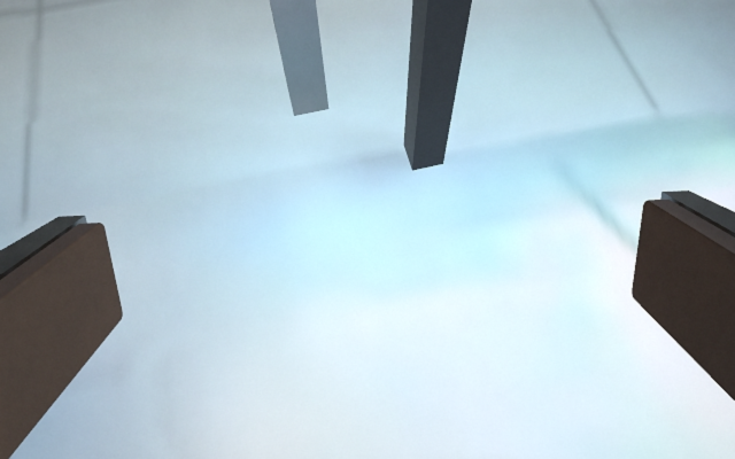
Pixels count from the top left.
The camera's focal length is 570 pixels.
Depth check: which is nearer the camera, the point at (299, 23) or the point at (33, 417)?
Answer:
The point at (33, 417)
How far is the point at (82, 271) from where the picture was taken, in centimetres?
Answer:
7.2 cm
For this image, determine the depth of the point at (83, 295). Use centimetres.
Answer:
7.2 cm
Is the point at (74, 363) less than 10 cm from the camera?
Answer:
Yes
How far does the camera sit from the point at (60, 226), in centimetres?
Answer:
7.5 cm
Depth estimate for the point at (31, 341), please. Use centimetres.
Answer:
6.1 cm
